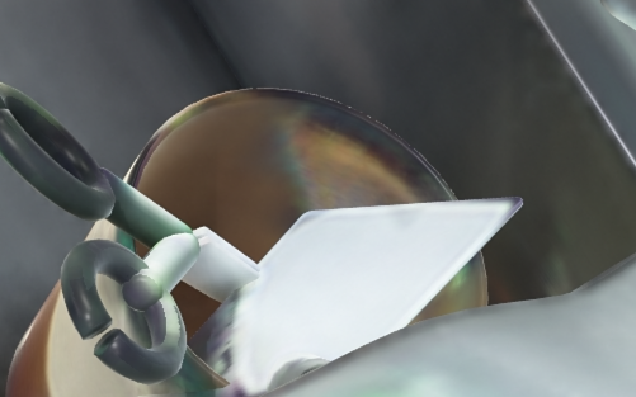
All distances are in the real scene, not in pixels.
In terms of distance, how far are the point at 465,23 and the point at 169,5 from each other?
108mm

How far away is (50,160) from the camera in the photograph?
56.0 cm

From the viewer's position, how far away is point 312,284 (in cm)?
60.5

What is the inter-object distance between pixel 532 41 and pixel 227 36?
11.4cm

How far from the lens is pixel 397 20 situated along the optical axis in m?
0.68

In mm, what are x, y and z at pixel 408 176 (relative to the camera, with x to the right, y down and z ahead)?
(19, -4, 638)

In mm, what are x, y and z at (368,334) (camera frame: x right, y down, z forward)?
(9, 25, 576)

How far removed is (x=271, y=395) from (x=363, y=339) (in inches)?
3.60

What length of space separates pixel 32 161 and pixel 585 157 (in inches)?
5.24

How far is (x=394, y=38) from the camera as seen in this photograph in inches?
26.75

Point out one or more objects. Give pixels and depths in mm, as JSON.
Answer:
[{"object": "dark green scissors", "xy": [79, 192], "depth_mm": 563}]

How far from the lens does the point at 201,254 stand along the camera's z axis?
60.6 centimetres

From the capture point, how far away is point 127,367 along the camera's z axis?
0.54 m

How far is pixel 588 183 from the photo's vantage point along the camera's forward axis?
63.9cm

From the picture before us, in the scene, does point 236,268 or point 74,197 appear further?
point 236,268

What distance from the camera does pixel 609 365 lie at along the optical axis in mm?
498
